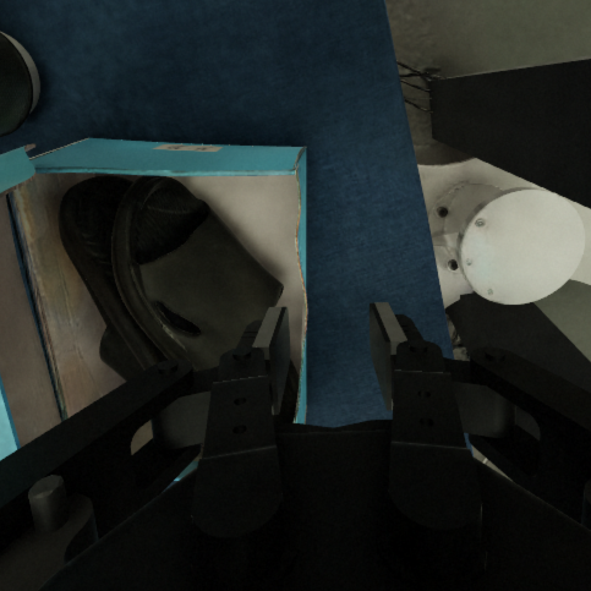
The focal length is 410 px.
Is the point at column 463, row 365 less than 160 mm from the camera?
yes
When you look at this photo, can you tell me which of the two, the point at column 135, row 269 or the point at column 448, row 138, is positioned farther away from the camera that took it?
My answer is the point at column 448, row 138.
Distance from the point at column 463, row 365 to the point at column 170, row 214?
Roughly 285 mm.
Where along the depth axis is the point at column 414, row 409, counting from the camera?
That's 79 mm.
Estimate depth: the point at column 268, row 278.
It's about 360 mm away.
